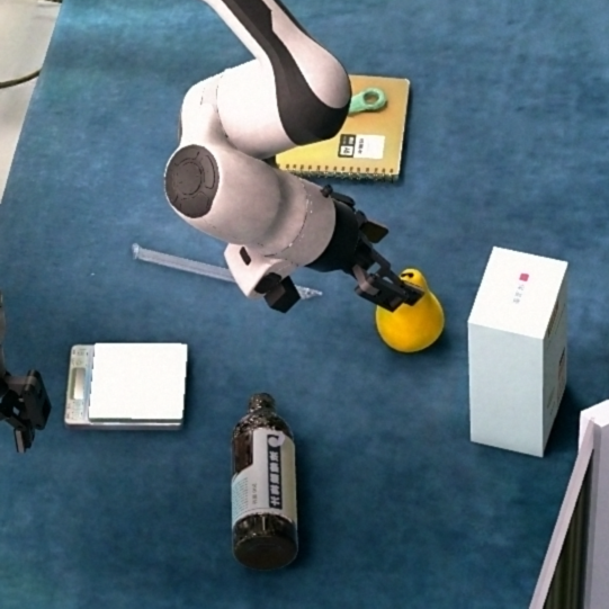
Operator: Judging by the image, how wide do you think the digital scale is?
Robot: 0.13 m
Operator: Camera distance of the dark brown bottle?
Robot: 3.46 m
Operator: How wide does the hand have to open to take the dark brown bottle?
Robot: 0.07 m
